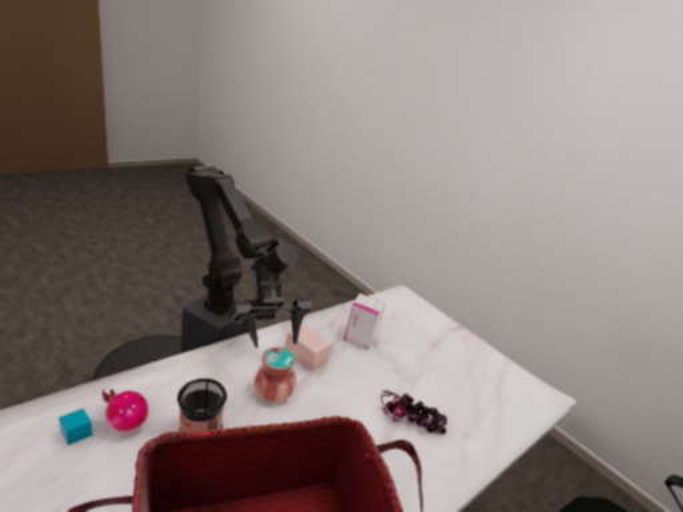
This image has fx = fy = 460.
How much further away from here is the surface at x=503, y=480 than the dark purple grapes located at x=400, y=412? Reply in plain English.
The extra depth of the surface at x=503, y=480 over the dark purple grapes located at x=400, y=412 is 0.80 m.

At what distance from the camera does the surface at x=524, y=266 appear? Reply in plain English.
Relative to the camera, the surface at x=524, y=266 sits at a depth of 2.06 m.

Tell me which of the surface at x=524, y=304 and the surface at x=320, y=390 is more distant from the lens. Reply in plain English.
Seen from the camera, of the surface at x=524, y=304 and the surface at x=320, y=390 the further one is the surface at x=524, y=304.

